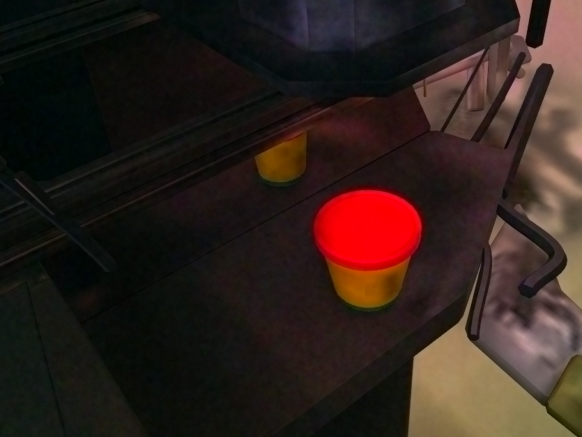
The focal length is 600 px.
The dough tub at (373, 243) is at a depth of thirty-eight centimetres.
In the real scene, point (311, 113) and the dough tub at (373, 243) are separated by twelve centimetres, point to point.
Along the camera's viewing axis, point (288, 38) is twenty-nine centimetres out.
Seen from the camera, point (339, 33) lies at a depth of twenty-seven centimetres.
